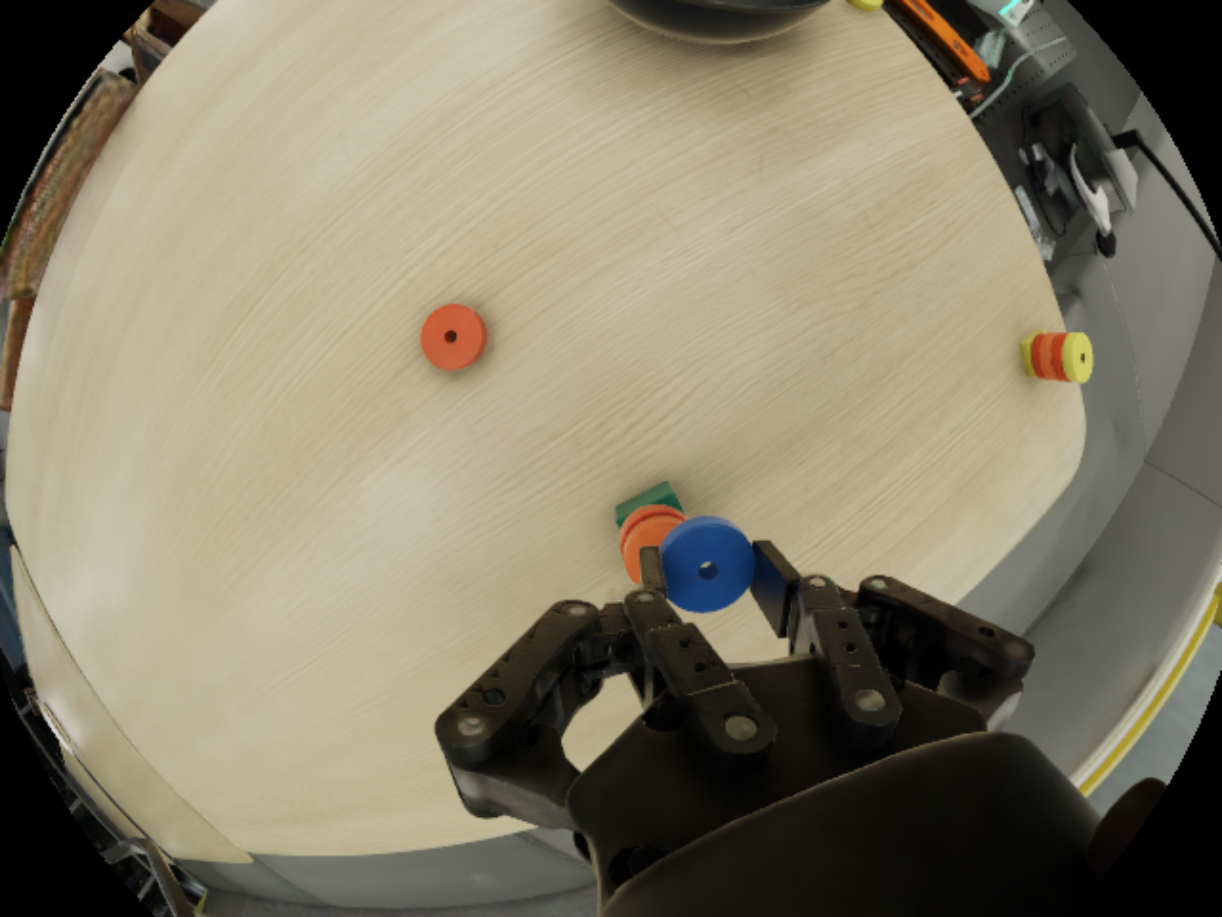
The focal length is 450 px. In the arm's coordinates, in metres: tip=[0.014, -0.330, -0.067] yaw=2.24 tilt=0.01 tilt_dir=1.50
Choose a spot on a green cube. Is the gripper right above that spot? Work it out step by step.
Green cube: at (638, 501)
Spot straight below the gripper: (689, 534)
Gap right in the image ≈ -0.021 m
Gap up in the image ≈ 0.003 m
Image right, in the arm's axes = (cos(yaw), sin(yaw)) = (cos(2.24), sin(2.24)) = (-0.620, 0.784)
Image up, in the arm's axes = (-sin(yaw), cos(yaw)) = (-0.784, -0.620)
Move = gap right × image right + gap up × image up = -0.021 × (-0.620, 0.784) + 0.003 × (-0.784, -0.620) = (0.011, -0.018) m
New position = tip + move = (0.014, -0.330) + (0.011, -0.018) = (0.025, -0.348) m
Length of the move = √(0.011² + (-0.018)²) = 0.021 m
Lined up (within 0.02 m)? 0.021 ≥ 0.02, so no
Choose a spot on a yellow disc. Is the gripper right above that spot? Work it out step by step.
Yellow disc: at (1074, 344)
Spot straight below the gripper: (689, 534)
Gap right in the image ≈ 0.284 m
Gap up in the image ≈ 0.102 m
Image right, in the arm's axes = (cos(yaw), sin(yaw)) = (cos(2.24), sin(2.24)) = (-0.620, 0.784)
Image up, in the arm's axes = (-sin(yaw), cos(yaw)) = (-0.784, -0.620)
Move = gap right × image right + gap up × image up = 0.284 × (-0.620, 0.784) + 0.102 × (-0.784, -0.620) = (-0.256, 0.159) m
New position = tip + move = (0.014, -0.330) + (-0.256, 0.159) = (-0.242, -0.171) m
Length of the move = √((-0.256)² + 0.159²) = 0.301 m
Lined up (within 0.02 m)? 0.301 ≥ 0.02, so no
